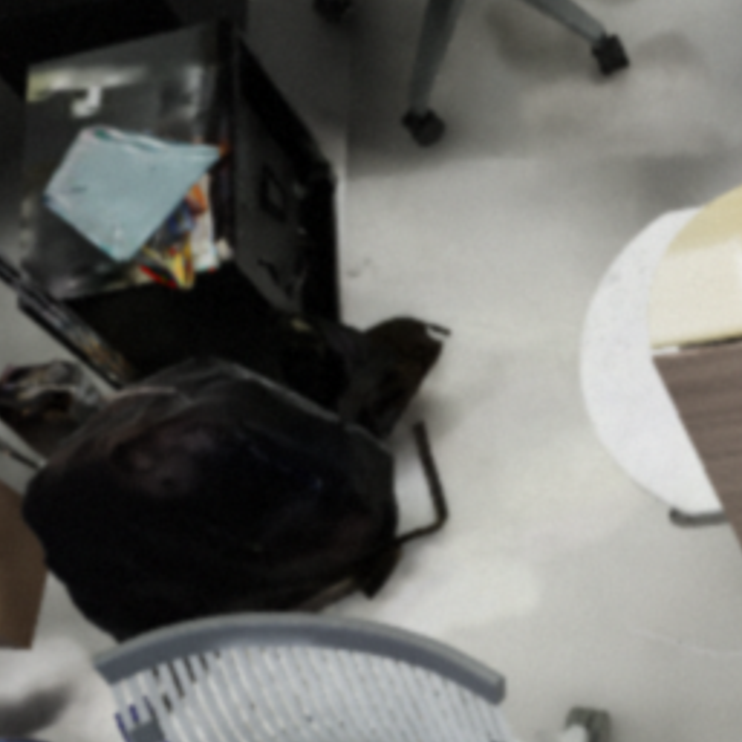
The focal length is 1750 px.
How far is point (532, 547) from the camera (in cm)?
260.4
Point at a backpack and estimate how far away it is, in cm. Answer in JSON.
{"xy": [189, 503], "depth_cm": 240.0}
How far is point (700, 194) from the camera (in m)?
2.761
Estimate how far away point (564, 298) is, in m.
2.755
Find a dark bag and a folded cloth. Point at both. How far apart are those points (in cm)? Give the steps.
Dark bag: pixel (310, 353), depth ≈ 250.9 cm
Folded cloth: pixel (128, 180), depth ≈ 237.7 cm
Offset across the image ≈ 32.9 cm
Depth offset = 250.9 − 237.7 = 13.2 cm
Straight-line distance = √(offset across the image² + depth offset²) = √(32.9² + 13.2²) = 35.4 cm
